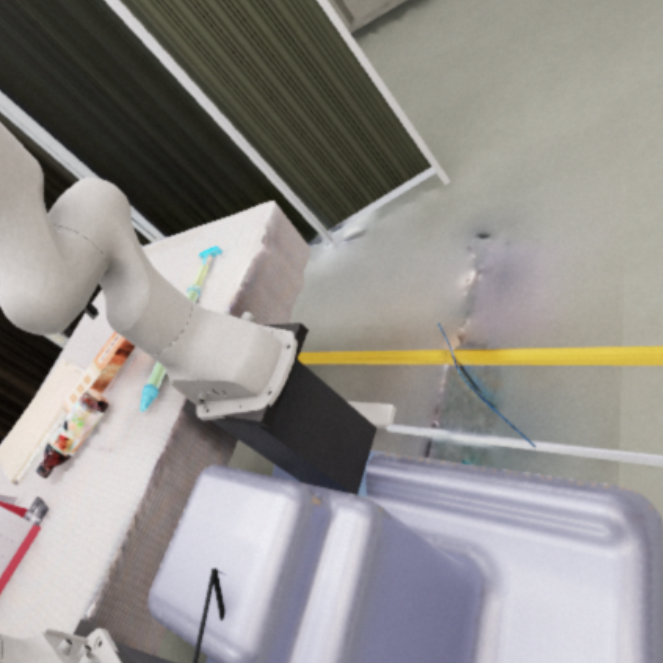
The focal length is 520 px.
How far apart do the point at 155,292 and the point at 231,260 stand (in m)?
0.42

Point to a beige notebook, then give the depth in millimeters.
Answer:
[19,438], 1215 millimeters

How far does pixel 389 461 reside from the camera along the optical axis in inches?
41.25

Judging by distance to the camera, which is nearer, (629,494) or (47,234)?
(47,234)

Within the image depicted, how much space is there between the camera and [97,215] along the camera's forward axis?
25.75 inches

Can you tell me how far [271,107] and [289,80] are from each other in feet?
0.36

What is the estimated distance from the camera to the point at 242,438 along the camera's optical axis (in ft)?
3.19

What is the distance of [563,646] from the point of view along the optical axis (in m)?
0.79

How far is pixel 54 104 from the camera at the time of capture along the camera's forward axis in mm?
1616

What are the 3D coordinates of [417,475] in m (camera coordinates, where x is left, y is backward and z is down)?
(-0.127, -0.998, 0.244)

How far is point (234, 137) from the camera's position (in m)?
1.79

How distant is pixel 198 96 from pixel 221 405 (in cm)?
129.1

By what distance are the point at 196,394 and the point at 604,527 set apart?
1.970 feet

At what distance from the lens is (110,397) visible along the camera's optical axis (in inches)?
43.08

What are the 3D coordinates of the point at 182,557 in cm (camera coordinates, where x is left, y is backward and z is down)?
(20.8, -68.3, 28.7)

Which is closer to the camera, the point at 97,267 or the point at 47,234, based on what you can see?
the point at 47,234

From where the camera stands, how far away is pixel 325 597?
63.7cm
